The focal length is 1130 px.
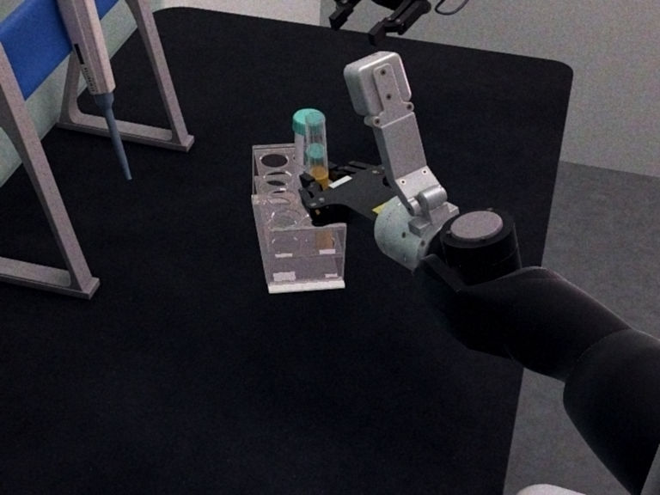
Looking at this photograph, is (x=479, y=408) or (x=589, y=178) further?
(x=589, y=178)

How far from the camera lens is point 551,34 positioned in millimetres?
2615

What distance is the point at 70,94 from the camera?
133.2 cm

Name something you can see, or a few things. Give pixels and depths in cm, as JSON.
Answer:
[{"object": "test tube", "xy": [314, 133], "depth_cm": 104.0}]

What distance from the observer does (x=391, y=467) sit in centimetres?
97.0

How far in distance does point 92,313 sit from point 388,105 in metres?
0.398

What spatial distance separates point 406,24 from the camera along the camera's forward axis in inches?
43.83

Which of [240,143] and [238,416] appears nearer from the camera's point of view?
[238,416]

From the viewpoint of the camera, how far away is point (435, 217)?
2.978ft

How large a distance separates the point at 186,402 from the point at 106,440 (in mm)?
80

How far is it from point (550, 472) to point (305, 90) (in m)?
0.924

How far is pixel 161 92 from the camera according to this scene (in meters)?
1.295

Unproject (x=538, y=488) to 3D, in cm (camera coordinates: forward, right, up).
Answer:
(165.4, 30.5, -35.3)

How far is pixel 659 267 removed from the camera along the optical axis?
248.9 centimetres

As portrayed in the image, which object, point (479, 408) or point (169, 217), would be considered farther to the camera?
point (169, 217)

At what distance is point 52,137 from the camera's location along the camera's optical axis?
53.18 inches

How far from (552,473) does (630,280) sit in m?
0.604

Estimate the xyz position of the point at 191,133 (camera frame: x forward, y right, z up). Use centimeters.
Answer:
(137.0, -16.9, 13.8)
